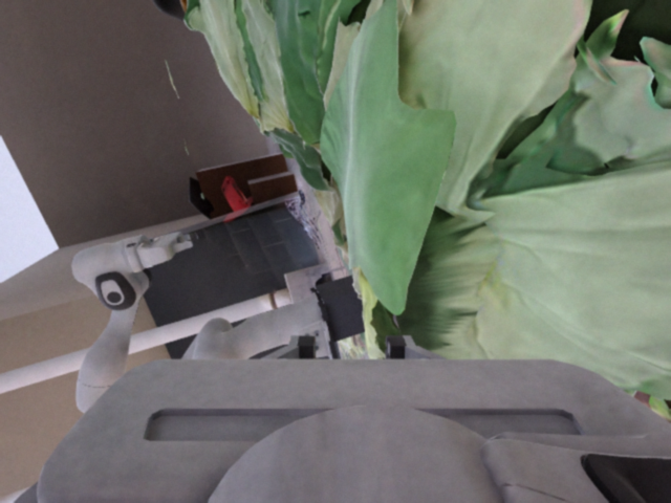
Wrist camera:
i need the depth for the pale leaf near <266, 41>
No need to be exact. 72 centimetres
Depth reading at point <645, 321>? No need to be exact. 26 centimetres
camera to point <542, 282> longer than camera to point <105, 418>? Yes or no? yes
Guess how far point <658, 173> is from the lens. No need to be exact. 22 centimetres
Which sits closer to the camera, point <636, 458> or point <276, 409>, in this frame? point <636, 458>
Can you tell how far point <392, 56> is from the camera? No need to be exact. 29 centimetres
